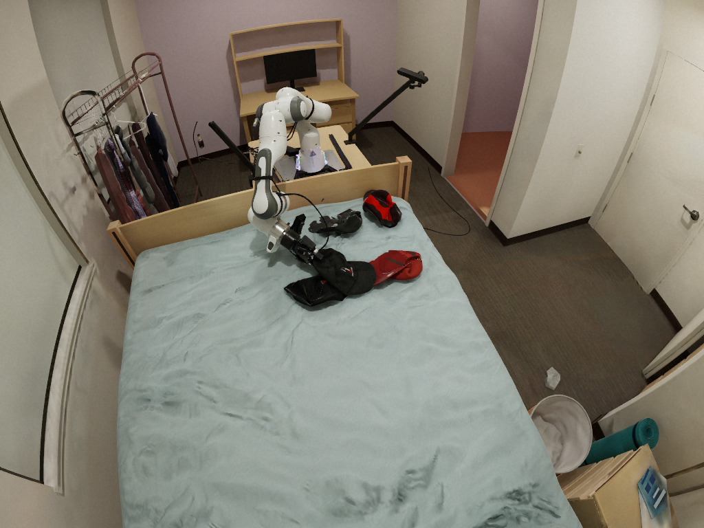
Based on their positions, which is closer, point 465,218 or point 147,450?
point 147,450

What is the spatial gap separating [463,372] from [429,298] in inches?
12.57

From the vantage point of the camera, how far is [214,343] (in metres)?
1.059

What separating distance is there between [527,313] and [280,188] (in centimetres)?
187.3

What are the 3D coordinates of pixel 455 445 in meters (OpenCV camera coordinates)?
(0.312, 0.546, 0.792)

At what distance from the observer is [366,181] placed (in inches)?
60.50

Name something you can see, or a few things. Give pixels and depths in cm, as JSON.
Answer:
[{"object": "dark cap", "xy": [309, 292], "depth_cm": 114.6}, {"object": "black cap", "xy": [351, 280], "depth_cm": 119.3}, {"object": "red cap", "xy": [394, 260], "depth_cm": 129.1}]

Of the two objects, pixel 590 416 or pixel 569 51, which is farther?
pixel 590 416

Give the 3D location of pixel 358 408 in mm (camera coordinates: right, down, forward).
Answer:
(20, 446, 891)

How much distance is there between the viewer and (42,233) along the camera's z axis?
1034 millimetres

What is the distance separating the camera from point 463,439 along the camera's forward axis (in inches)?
31.69

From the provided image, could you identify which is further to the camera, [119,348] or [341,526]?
[119,348]

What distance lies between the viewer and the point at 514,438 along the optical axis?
777mm

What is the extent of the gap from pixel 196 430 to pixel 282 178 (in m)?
1.343

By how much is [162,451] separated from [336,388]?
2.083 ft

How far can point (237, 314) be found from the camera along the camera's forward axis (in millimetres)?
1136

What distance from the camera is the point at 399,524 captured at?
64.4 centimetres

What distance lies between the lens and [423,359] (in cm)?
99.4
